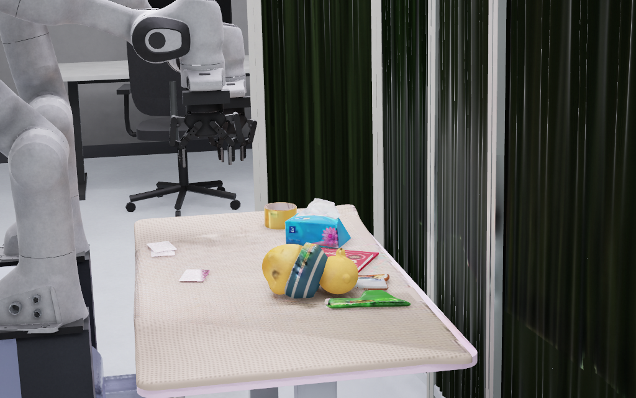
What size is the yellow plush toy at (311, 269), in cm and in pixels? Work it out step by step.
Actual span ≈ 19.8 cm
Edge pixels: (263, 274), (355, 265)
Span in the image = √((355 - 263)² + (274 - 265)²) = 92 px
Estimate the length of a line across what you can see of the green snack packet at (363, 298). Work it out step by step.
Actual span ≈ 14.9 cm
Edge pixels: (324, 300), (396, 298)
Span in the image = √((396 - 324)² + (300 - 298)²) = 72 px
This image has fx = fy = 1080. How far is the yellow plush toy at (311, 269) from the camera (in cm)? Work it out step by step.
Distance = focal length · actual span / span in the image = 1080 · 19.8 / 92 = 232.4 cm
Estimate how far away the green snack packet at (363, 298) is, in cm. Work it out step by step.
Distance = focal length · actual span / span in the image = 1080 · 14.9 / 72 = 223.5 cm
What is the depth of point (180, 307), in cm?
226.2
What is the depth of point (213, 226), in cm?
289.6
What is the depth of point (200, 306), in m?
2.263
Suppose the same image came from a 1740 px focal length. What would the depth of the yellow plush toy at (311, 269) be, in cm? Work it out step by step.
Distance = focal length · actual span / span in the image = 1740 · 19.8 / 92 = 374.5 cm
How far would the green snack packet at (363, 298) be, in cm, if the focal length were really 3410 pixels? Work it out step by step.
Distance = focal length · actual span / span in the image = 3410 · 14.9 / 72 = 705.7 cm
